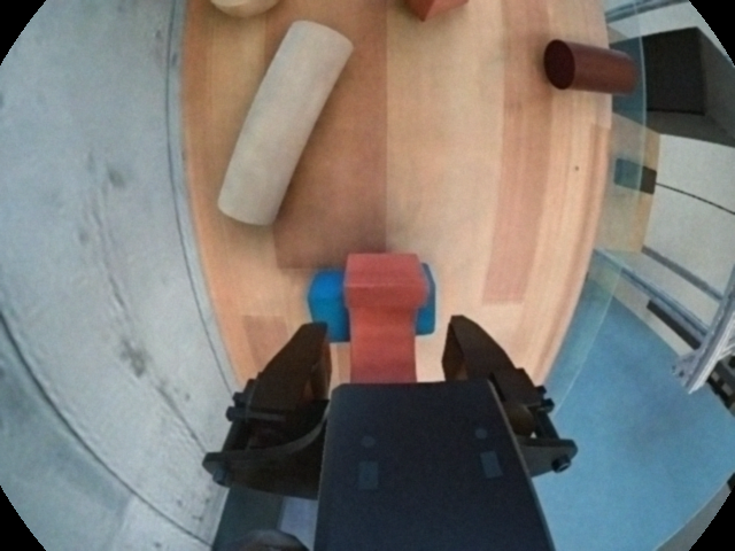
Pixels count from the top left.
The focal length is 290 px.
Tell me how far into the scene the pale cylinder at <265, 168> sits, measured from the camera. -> roughly 107mm
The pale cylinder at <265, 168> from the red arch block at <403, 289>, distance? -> roughly 72mm
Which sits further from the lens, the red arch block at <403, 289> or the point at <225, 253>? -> the point at <225, 253>
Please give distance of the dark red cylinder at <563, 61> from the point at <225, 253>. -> roughly 206mm
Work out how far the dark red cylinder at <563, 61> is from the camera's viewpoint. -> roughly 90mm
